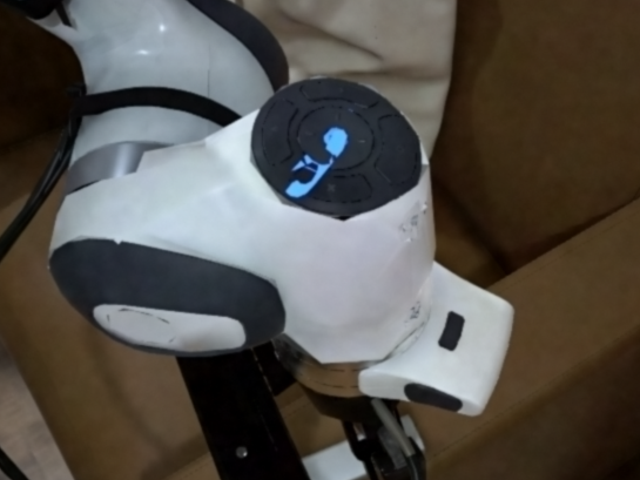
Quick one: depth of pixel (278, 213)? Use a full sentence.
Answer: The picture puts pixel (278, 213) at a depth of 41.4 centimeters.
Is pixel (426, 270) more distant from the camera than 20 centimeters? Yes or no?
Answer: Yes
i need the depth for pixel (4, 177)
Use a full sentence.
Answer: Pixel (4, 177) appears at a camera distance of 120.9 centimeters.
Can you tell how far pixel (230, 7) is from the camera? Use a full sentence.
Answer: The camera is separated from pixel (230, 7) by 51.2 centimeters.
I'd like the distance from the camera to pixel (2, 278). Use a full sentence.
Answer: Looking through the camera, pixel (2, 278) is about 114.8 centimeters away.
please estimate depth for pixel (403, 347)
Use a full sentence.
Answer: The range from the camera to pixel (403, 347) is 52.2 centimeters.
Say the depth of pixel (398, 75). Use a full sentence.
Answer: The depth of pixel (398, 75) is 105.0 centimeters.
